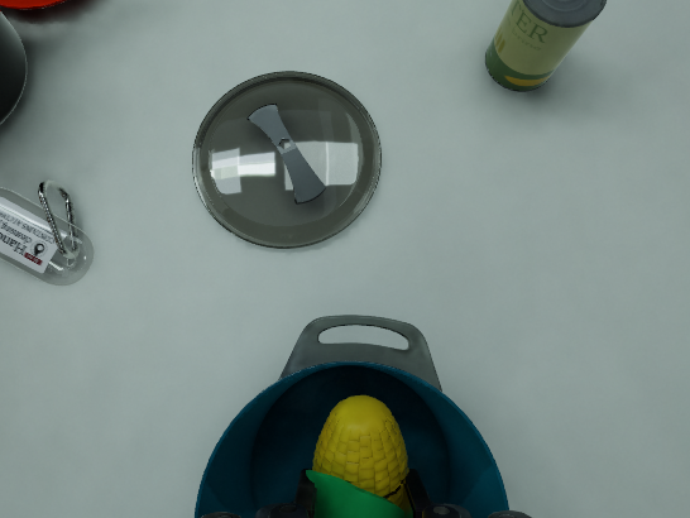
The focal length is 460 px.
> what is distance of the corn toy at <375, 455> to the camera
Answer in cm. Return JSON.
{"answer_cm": 16.4}
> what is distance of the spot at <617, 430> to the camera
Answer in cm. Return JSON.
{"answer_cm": 25.2}
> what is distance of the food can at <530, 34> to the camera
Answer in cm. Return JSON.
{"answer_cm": 24.2}
